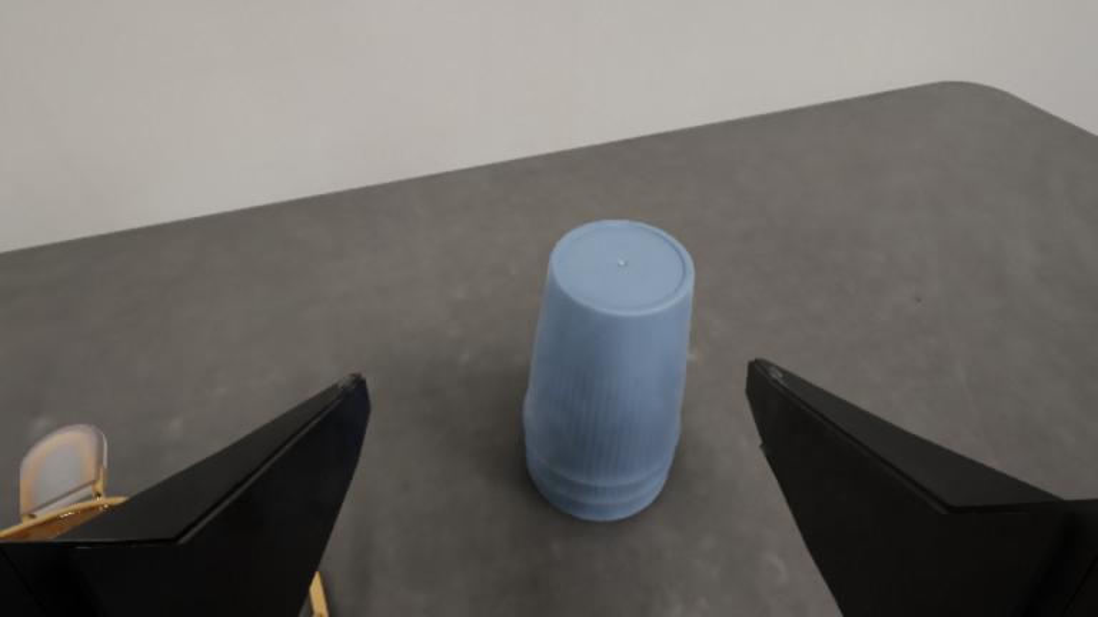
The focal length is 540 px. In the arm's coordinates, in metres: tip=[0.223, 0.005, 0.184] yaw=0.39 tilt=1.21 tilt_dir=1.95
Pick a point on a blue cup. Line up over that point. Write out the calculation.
Blue cup: at (589, 412)
Where the gripper would land: (555, 610)
Error right in the image: about 0.016 m
Error up in the image: about 0.051 m
Image right, in the arm's axes = (cos(yaw), sin(yaw)) = (cos(0.39), sin(0.39)) = (0.925, 0.380)
Image up, in the arm's axes = (-sin(yaw), cos(yaw)) = (-0.380, 0.925)
Move = error right * image right + error up * image up = 0.016 * (0.925, 0.380) + 0.051 * (-0.380, 0.925) = (-0.005, 0.053) m
Goal = tip + move = (0.223, 0.005) + (-0.005, 0.053) = (0.218, 0.058) m
Length of the move = sqrt((-0.005)^2 + 0.053^2) = 0.053 m
Already lined up (within 0.02 m)? 0.053 >= 0.02, so no
